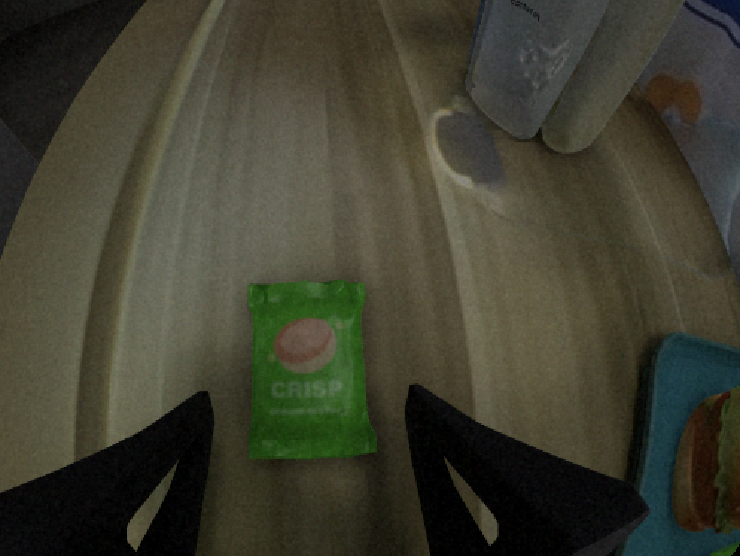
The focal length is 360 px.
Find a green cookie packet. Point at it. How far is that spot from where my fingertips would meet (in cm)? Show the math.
Where the fingertips would meet: at (308, 406), depth ≈ 10.5 cm
Green cookie packet: at (301, 351), depth ≈ 13.3 cm
Ahead = object depth - fingertip depth = 13.3 - 10.5 = 2.8 cm
Right of the fingertips ≈ -0.4 cm
Down from the fingertips ≈ -1.0 cm
Total distance = √(ahead² + right² + down²) = √(2.8² + (-0.4)² + (-1.0)²) = 3.0 cm
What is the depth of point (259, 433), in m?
0.13
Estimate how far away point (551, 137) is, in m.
0.19
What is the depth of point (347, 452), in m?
0.12
